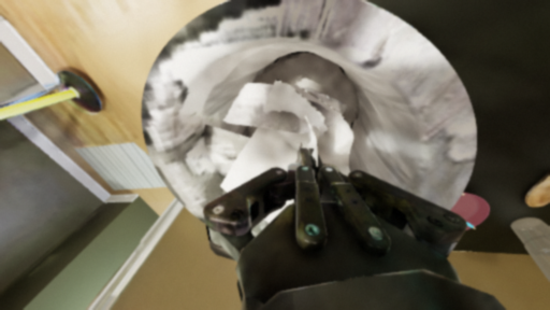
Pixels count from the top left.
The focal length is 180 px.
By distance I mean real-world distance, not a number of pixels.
Between point x=488, y=94 and point x=483, y=181, the distance is 234 mm.
Taking depth into account, point x=144, y=149 and point x=401, y=160 are 2006 mm apart.
Between point x=488, y=94 and point x=280, y=114, the one lying at greater depth is point x=488, y=94.
